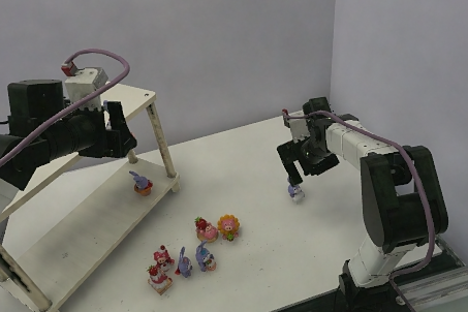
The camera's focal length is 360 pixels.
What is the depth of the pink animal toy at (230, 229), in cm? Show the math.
Physical size: about 5.9 cm
Edge pixels: (224, 217), (234, 237)
Size in pixels = sqrt((234 - 224)^2 + (237 - 217)^2) = 22 px
Depth = focal length * physical size / size in pixels = 360 * 5.9 / 22 = 96.5 cm
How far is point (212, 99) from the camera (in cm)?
127.8
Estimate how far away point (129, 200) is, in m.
1.04
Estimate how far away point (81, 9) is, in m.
1.01
